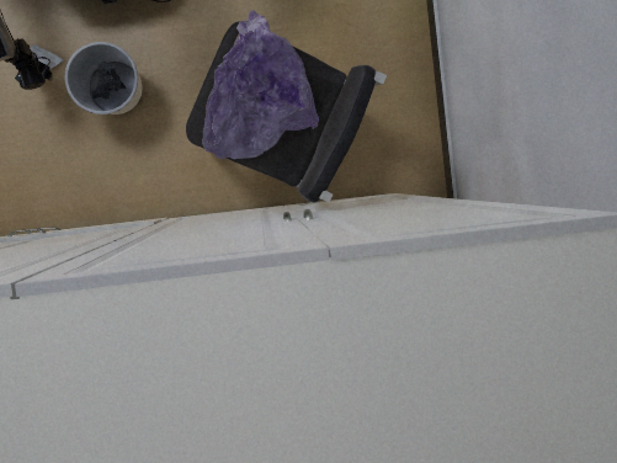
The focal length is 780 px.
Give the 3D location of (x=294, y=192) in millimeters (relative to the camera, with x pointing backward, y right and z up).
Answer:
(-2789, -48, 139)

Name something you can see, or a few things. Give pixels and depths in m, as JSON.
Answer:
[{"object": "purple plastic bag", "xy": [248, 117], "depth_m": 2.310}, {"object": "tall cabinet door", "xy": [286, 237], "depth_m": 1.246}]

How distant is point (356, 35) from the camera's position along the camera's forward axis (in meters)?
2.767

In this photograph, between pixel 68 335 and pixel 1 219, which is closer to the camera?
pixel 68 335

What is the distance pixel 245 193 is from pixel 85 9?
0.839 m

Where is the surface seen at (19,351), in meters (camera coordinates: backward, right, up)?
(-0.982, -0.364, -0.151)

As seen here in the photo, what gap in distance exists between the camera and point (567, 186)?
175.5 cm

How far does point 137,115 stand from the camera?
2.734 m

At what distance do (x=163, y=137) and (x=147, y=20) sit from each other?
0.406 m

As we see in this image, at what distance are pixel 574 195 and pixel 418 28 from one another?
1255 millimetres

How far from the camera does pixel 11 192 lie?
8.933 feet

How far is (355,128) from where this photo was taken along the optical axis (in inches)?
78.24

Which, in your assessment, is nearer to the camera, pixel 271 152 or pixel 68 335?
pixel 68 335

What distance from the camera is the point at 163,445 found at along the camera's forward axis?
100.2 cm

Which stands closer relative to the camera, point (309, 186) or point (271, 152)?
point (309, 186)

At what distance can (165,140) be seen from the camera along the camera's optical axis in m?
2.747

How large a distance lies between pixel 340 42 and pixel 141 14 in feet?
2.301

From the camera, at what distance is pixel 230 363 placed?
100.1 cm
